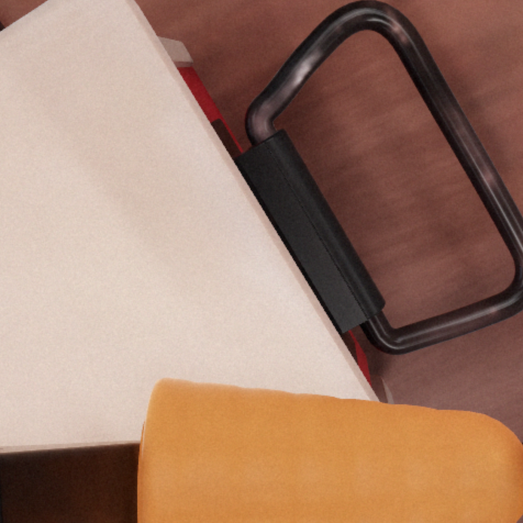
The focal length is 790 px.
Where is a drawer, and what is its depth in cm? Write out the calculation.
Location: (345, 295)
Endpoints: (296, 48), (459, 335)
Size in the image = sqrt((459 - 296)^2 + (335 - 48)^2) = 330 px
Real size ≈ 9.4 cm
Distance from the camera = focal length * real size / size in the image = 790 * 9.4 / 330 = 22.5 cm
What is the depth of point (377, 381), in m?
0.27
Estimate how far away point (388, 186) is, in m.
0.26
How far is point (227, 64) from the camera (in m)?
0.26
